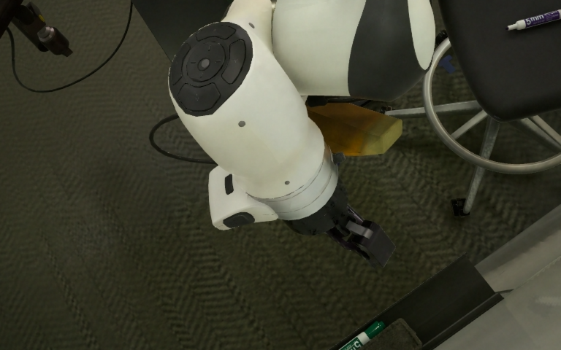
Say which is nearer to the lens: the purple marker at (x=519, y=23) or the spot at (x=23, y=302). purple marker at (x=519, y=23)
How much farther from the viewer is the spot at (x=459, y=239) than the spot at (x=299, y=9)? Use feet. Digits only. 4.0
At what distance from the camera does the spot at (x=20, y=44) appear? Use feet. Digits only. 6.7
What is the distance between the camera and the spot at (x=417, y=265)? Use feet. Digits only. 5.3
